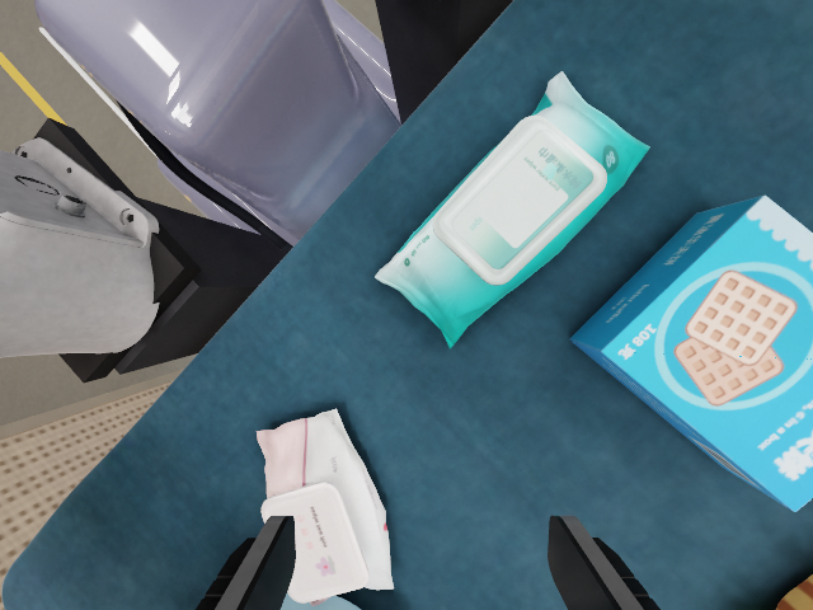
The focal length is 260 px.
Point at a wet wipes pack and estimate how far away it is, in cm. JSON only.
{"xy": [466, 231], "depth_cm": 17.7}
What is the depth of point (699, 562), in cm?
22.5
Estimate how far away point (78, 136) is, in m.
0.266
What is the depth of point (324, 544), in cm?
20.5
